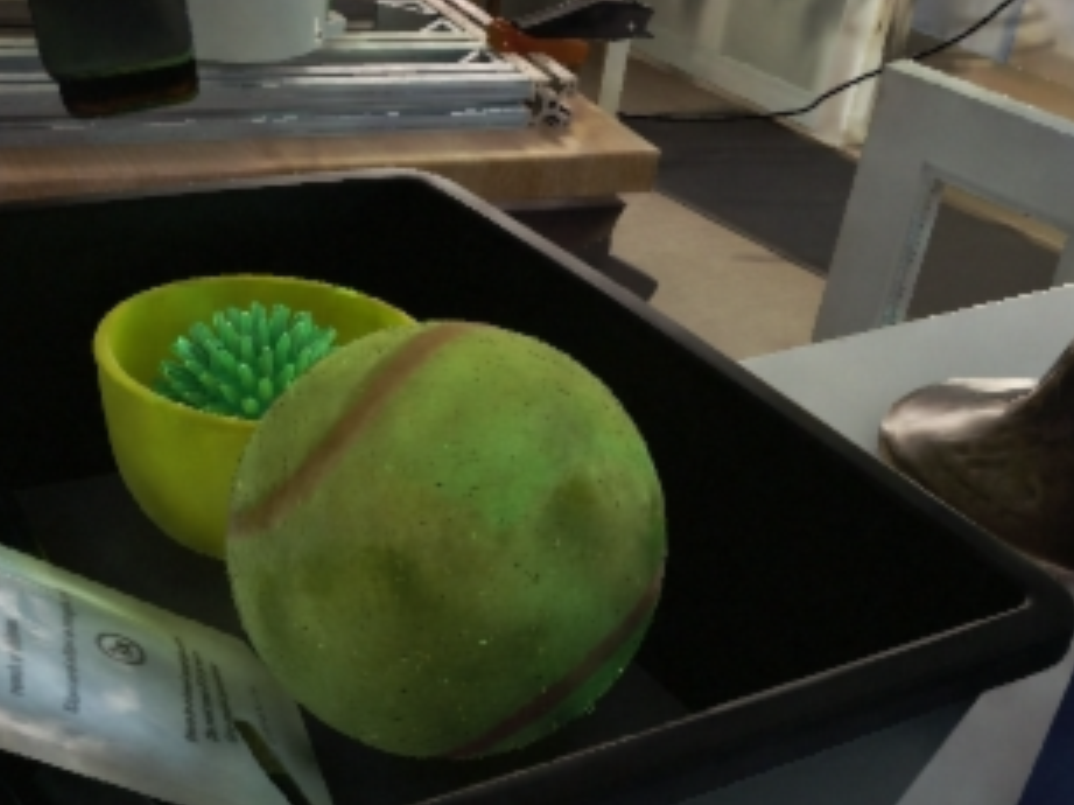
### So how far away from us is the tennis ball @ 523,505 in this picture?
20.6 cm

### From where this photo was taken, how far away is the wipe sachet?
21.4 cm

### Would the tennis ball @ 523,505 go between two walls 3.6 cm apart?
No

